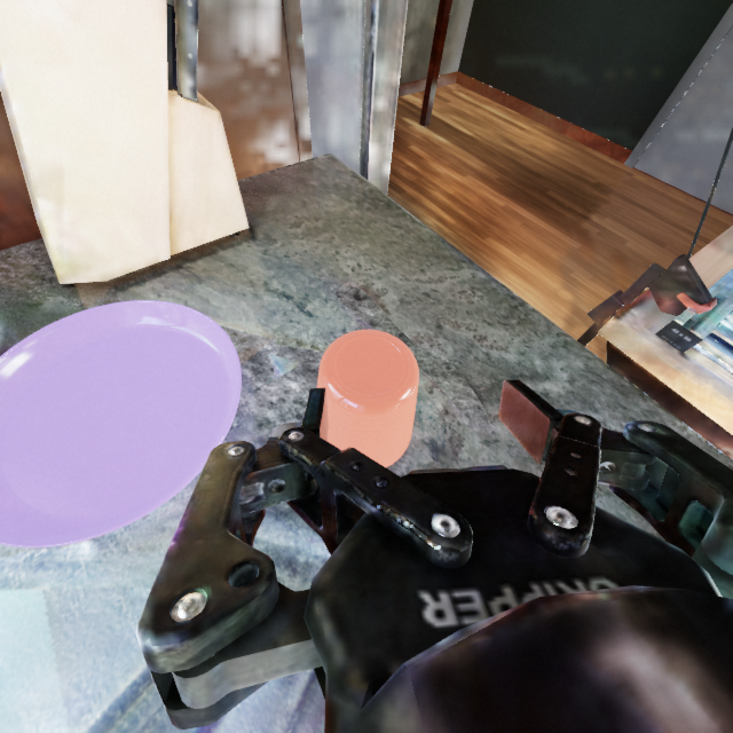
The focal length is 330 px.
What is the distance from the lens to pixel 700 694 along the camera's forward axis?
28 mm

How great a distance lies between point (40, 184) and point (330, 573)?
1.106 ft

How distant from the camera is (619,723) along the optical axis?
1.10 inches

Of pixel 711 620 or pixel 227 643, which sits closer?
pixel 711 620

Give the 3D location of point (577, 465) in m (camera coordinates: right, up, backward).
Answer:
(0.056, -0.026, -0.087)

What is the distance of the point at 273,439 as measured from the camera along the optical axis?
0.385 ft

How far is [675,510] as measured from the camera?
3.77 inches

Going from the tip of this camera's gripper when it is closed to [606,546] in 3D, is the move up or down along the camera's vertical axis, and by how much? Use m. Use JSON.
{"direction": "down", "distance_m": 0.026}

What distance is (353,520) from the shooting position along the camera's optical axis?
0.097 m

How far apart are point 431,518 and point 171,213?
1.170 feet

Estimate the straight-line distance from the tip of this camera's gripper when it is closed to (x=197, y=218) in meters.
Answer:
0.294

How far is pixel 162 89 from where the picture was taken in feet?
0.798

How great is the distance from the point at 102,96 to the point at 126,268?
13.7 cm

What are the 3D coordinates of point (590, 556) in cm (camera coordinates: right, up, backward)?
(4.7, -4.0, -6.9)

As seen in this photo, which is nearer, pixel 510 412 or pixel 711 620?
pixel 711 620

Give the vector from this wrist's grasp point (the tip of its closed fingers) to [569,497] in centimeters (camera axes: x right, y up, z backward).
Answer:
(2.5, -1.7, 9.4)

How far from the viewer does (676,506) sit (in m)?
0.095

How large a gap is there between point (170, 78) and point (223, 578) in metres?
0.352

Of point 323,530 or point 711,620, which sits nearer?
point 711,620

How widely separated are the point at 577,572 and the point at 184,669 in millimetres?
75

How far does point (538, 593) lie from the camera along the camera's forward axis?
0.062 metres

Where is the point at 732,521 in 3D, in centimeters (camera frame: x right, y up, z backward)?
(8.2, -3.5, -7.4)

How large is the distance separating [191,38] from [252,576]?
1.137ft

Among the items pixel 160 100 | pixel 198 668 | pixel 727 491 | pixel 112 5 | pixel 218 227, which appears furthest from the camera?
pixel 218 227

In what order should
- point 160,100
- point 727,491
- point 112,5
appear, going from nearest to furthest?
point 727,491
point 112,5
point 160,100

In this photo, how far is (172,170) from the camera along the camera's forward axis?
0.935ft

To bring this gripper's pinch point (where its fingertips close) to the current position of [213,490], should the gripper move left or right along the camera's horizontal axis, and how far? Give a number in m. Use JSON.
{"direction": "left", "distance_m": 0.062}
